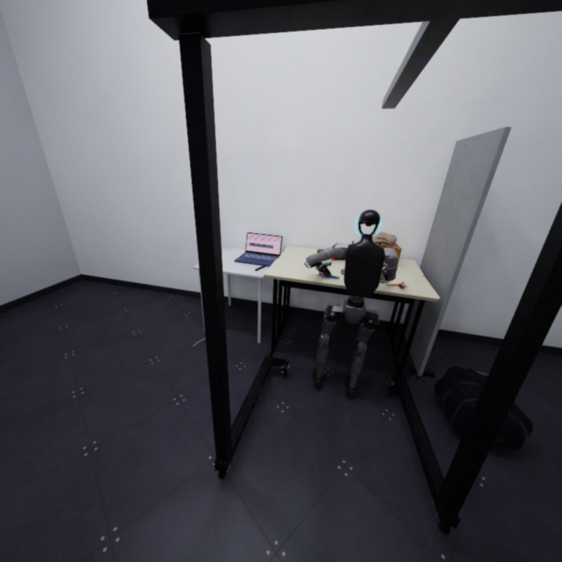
Question: Is the distance from the camera to the laptop at (274, 247) smaller than the distance from the camera to the spot at pixel (360, 157)?
Answer: No.

Question: Is the distance from the camera to the spot at pixel (459, 280) smaller than the distance from the camera to the spot at pixel (259, 422)?
Answer: No.

Question: Is the distance from the camera to the spot at pixel (200, 299) smaller than the distance from the camera to the spot at pixel (552, 495)?
Answer: No.

Question: How far does the camera sit from the spot at pixel (507, 172)? Roughly is fine.
Answer: 6ft.

